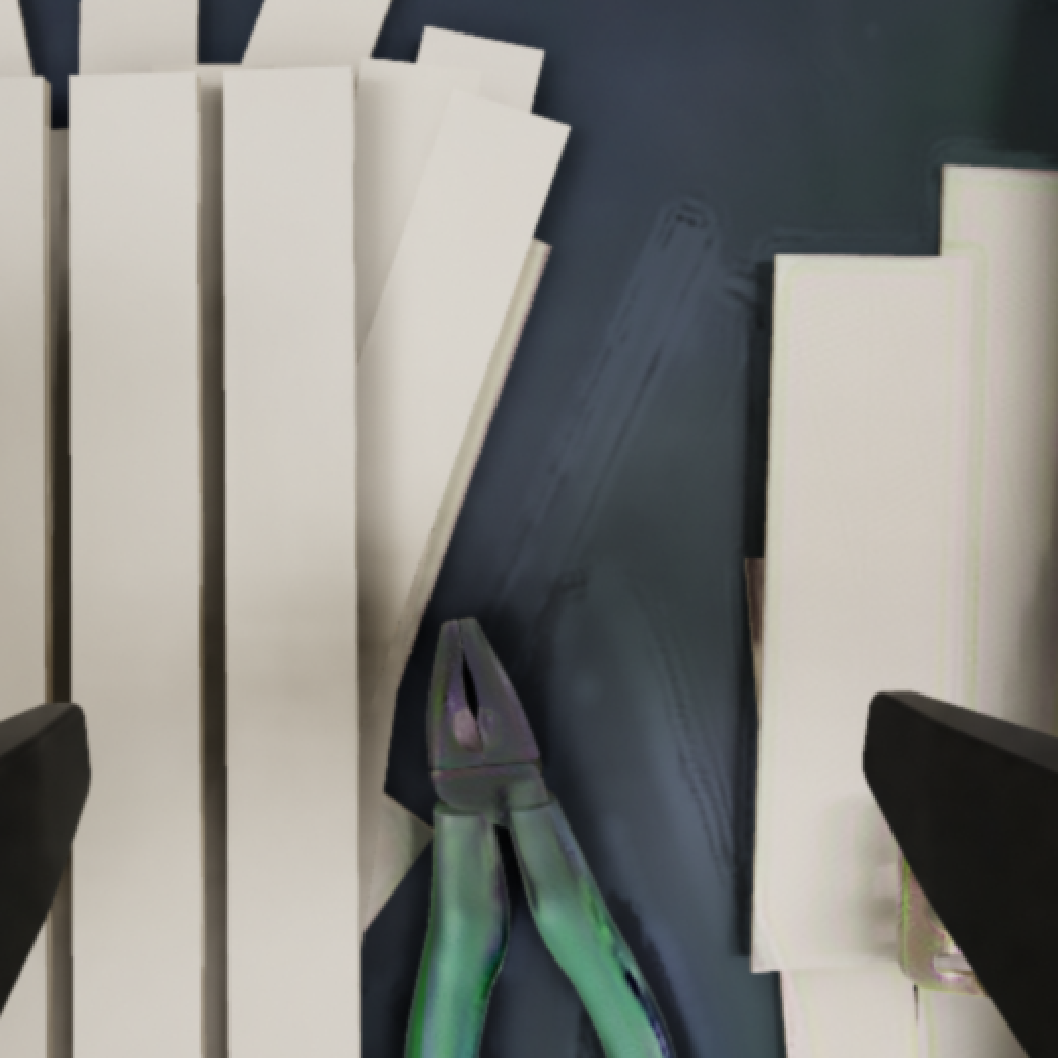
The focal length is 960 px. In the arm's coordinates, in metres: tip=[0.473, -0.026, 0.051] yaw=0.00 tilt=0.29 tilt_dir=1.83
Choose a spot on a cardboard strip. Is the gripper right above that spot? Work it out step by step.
Cardboard strip: pixel (297, 606)
Going straight down, the gripper lands at: (478, 644)
Gap right in the picture ≈ -0.036 m
Gap up in the picture ≈ 0.008 m
Picture right, in the arm's axes = (cos(yaw), sin(yaw)) = (cos(0.00), sin(0.00)) = (1.000, 0.000)
Picture up, in the arm's axes = (-sin(yaw), cos(yaw)) = (0.000, 1.000)
Move = gap right × picture right + gap up × picture up = -0.036 × (1.000, 0.000) + 0.008 × (0.000, 1.000) = (-0.036, 0.008) m
Goal = tip + move = (0.473, -0.026) + (-0.036, 0.008) = (0.437, -0.018) m
Length of the move = √((-0.036)² + 0.008²) = 0.037 m
Lined up (within 0.02 m)? 0.037 ≥ 0.02, so no
